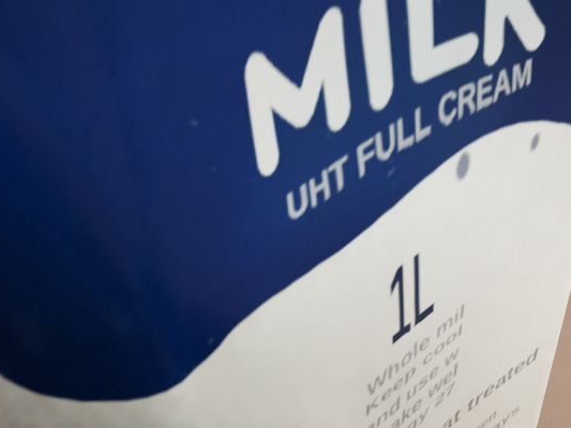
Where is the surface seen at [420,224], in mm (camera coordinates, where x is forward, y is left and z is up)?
(91, -15, -1)

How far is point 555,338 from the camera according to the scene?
132 millimetres

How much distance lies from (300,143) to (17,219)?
0.027m

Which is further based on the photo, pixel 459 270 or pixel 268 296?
pixel 459 270

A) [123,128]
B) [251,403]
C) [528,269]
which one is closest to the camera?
[123,128]

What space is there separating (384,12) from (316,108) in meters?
0.011

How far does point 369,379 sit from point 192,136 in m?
0.045

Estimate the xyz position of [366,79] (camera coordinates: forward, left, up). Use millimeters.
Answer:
(76, -8, 13)

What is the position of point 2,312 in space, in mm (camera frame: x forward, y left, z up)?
(65, 23, -8)

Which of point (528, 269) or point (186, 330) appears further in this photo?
point (528, 269)

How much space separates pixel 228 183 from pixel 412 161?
0.078 feet

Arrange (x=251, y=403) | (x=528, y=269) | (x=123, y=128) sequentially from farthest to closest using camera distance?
1. (x=528, y=269)
2. (x=251, y=403)
3. (x=123, y=128)

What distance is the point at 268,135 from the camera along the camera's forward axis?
7.2cm

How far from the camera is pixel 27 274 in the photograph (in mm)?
63

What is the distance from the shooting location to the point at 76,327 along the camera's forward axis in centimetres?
6.7

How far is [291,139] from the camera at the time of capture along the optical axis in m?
0.074

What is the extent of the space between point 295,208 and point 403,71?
17mm

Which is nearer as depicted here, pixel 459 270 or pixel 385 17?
pixel 385 17

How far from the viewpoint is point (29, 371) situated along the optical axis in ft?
0.227

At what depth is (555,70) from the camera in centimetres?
9.2

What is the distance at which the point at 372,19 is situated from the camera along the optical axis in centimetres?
7.4

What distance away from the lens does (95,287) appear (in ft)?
0.216
